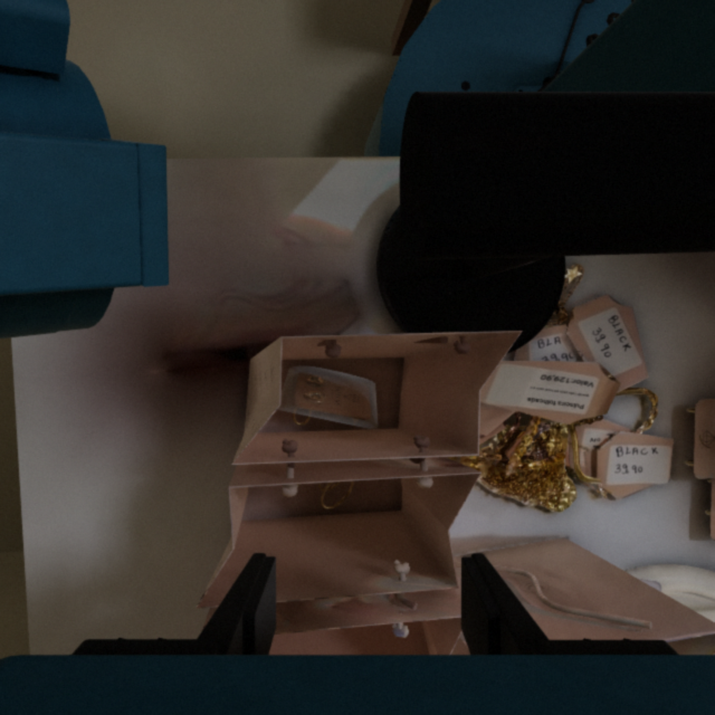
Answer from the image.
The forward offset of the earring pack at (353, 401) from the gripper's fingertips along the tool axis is 166 mm.
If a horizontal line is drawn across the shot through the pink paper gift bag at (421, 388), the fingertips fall below it.
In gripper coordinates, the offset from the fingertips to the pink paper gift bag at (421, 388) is 31 mm right, 50 mm up and 147 mm forward.
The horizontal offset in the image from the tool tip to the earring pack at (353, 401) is 6 mm left.
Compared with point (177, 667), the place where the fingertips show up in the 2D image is higher.
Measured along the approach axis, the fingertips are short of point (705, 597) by 223 mm.
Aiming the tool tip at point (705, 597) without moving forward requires 227 mm right and 95 mm down.
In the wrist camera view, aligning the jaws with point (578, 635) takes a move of 93 mm right and 53 mm down.
